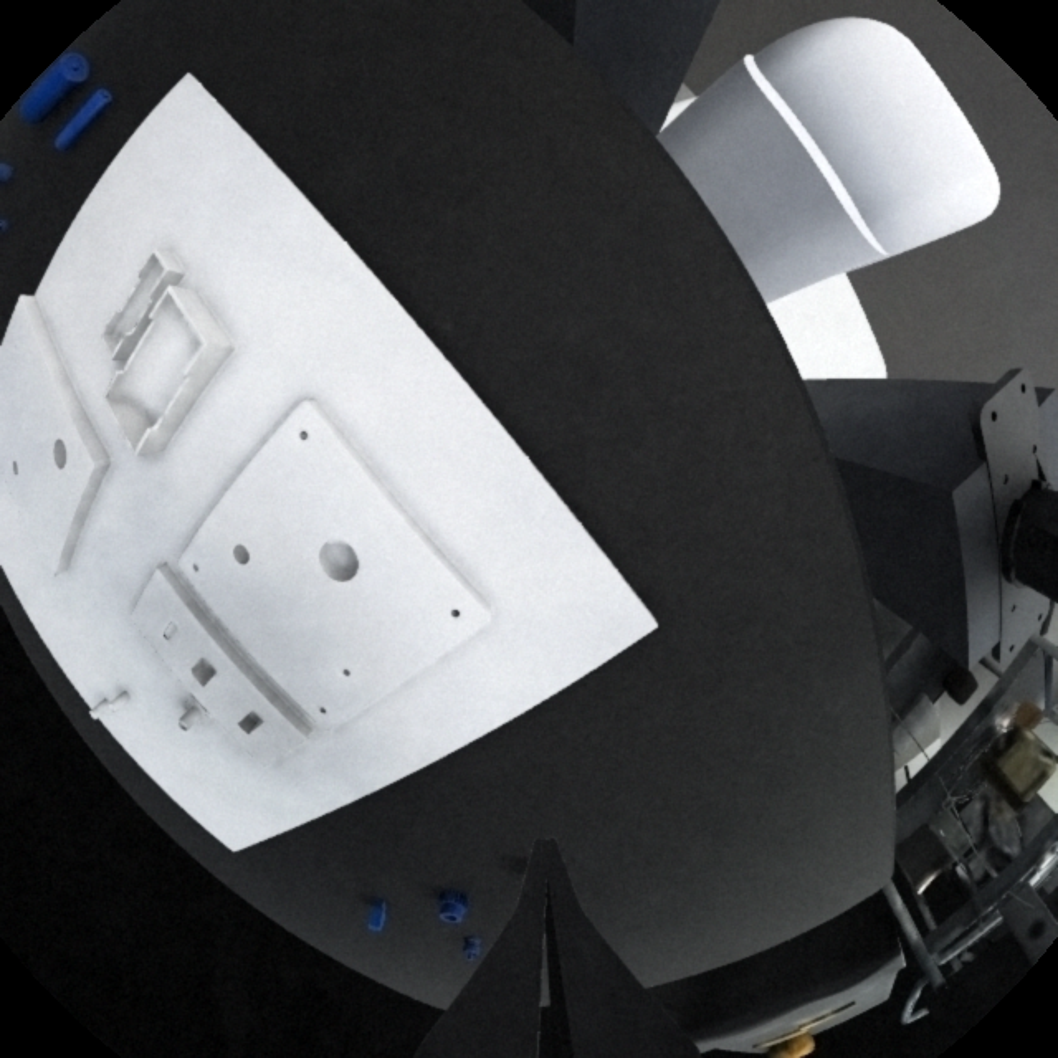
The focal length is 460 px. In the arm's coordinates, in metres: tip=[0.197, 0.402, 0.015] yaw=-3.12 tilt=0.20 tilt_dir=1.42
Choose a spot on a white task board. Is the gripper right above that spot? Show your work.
White task board: at (195, 324)
Where the gripper would land: (547, 684)
Offset right in the image: about -0.139 m
Offset up in the image: about 0.156 m
Image right, in the arm's axes = (cos(yaw), sin(yaw)) = (cos(-3.12), sin(-3.12)) = (-1.000, -0.022)
Image up, in the arm's axes = (-sin(yaw), cos(yaw)) = (0.022, -1.000)
Move = offset right * image right + offset up * image up = -0.139 * (-1.000, -0.022) + 0.156 * (0.022, -1.000) = (0.142, -0.153) m
Target = tip + move = (0.197, 0.402) + (0.142, -0.153) = (0.339, 0.249) m
Distance to move = sqrt(0.142^2 + (-0.153)^2) = 0.209 m
Lined up (within 0.02 m)? 0.209 >= 0.02, so no
